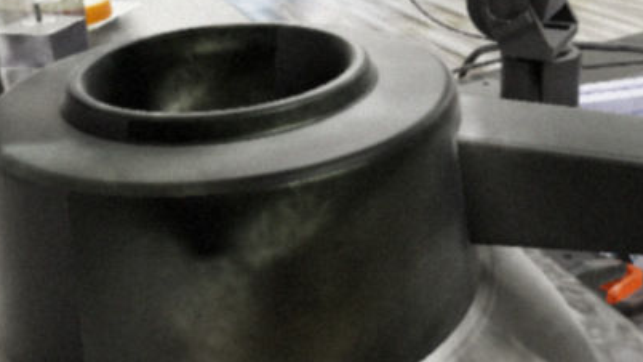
Please determine whether the spot at (234, 77) is closer to the camera than the spot at (499, 194).
no
Which is the more distant of the spot at (191, 196) and the spot at (224, 64)?
the spot at (224, 64)
Estimate, in the real 3D scene, the distance from the spot at (589, 237) to the spot at (191, 196).
7 centimetres
For my depth test, please say which of the spot at (589, 237) and the spot at (203, 228) is the farther object.
the spot at (589, 237)
Give me the range from the camera to the spot at (26, 322).
13 centimetres
What's the straight distance from the spot at (203, 228) over to the spot at (499, 194)?
6 centimetres
